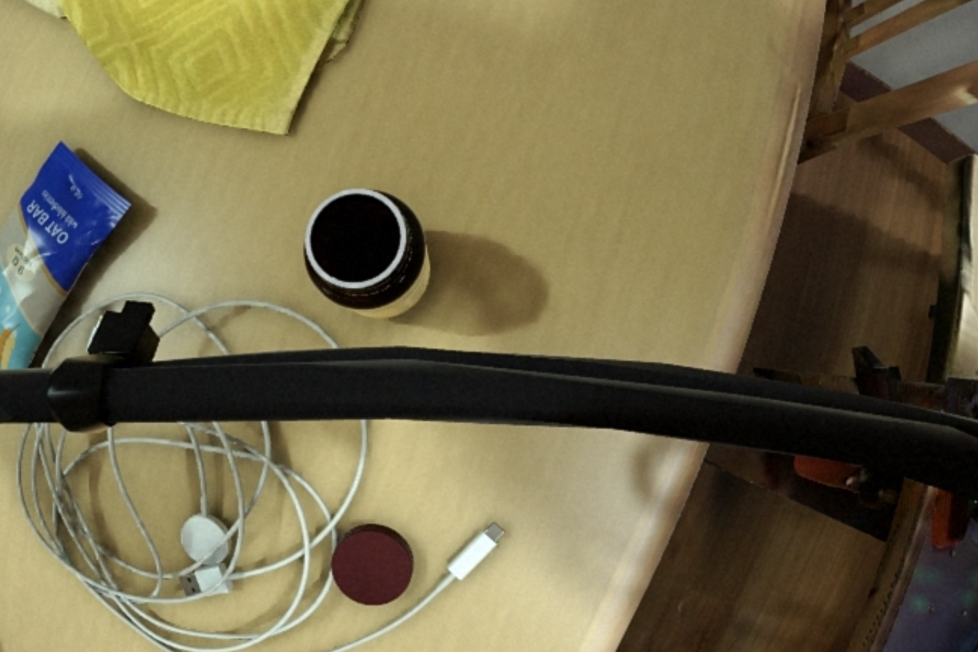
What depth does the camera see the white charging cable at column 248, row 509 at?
27.9cm
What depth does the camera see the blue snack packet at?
26.5cm
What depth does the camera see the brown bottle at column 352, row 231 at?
27.1cm
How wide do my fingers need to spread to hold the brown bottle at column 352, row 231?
4.6cm
